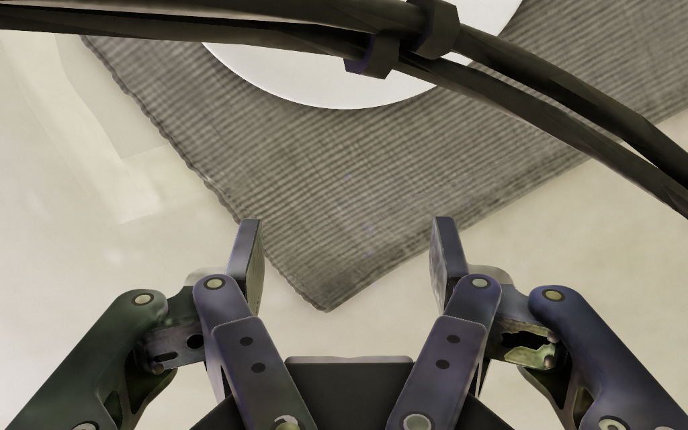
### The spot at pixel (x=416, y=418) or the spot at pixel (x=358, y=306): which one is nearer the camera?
spot at pixel (x=416, y=418)

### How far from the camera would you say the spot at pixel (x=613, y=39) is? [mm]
245

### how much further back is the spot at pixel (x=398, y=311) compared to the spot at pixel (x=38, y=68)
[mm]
66

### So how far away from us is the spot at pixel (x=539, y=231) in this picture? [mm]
294

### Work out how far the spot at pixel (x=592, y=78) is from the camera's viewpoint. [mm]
253

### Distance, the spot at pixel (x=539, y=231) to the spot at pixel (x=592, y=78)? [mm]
77

